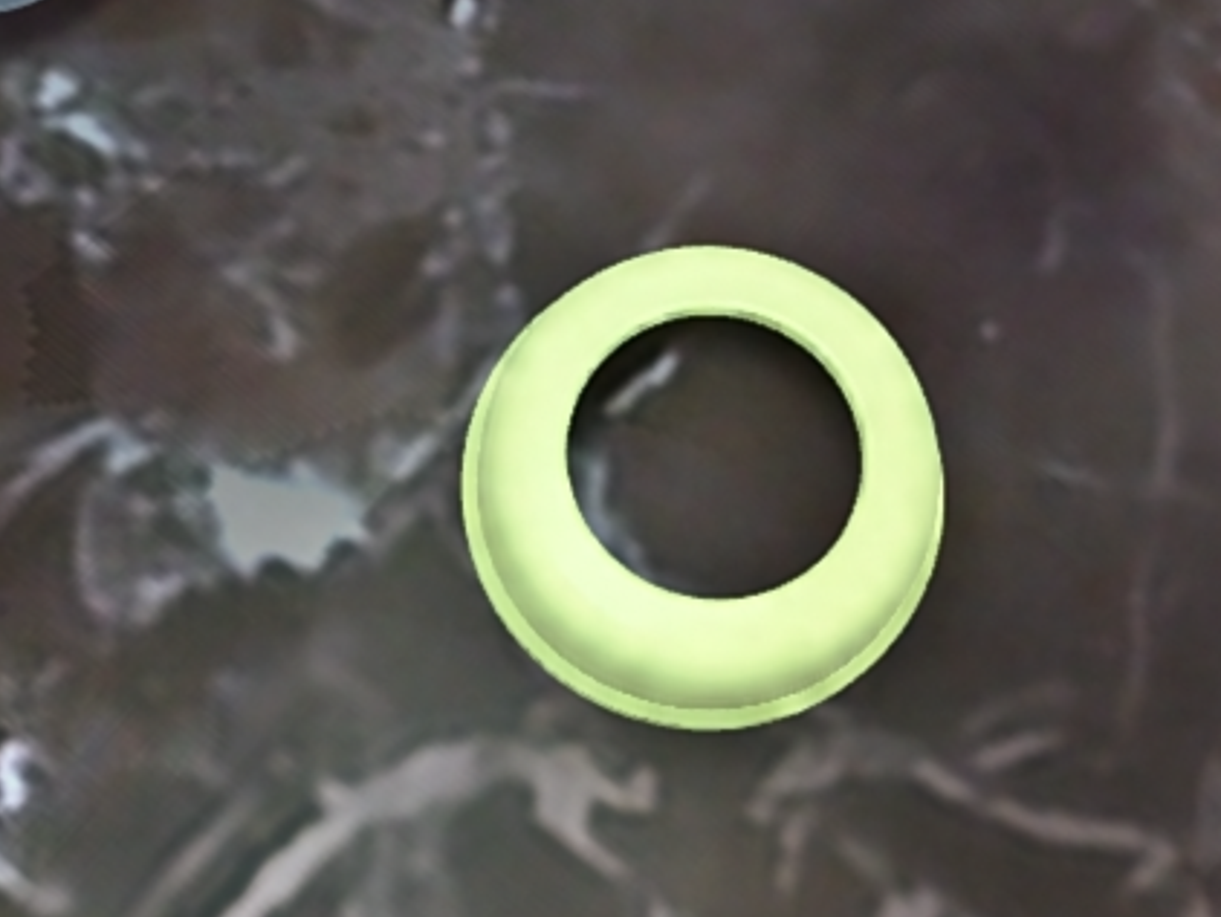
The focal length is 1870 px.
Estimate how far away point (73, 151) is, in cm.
26.3
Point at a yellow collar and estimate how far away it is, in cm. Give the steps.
Position in the image: (513, 536)
Opposite edges: (703, 246), (703, 728)
Span in pixels = 728 - 246 = 482 px
Actual span ≈ 6.2 cm
Distance = focal length * actual span / span in pixels = 1870 * 6.2 / 482 = 24.1 cm
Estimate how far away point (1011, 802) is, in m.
0.240
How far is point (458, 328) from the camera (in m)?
0.257
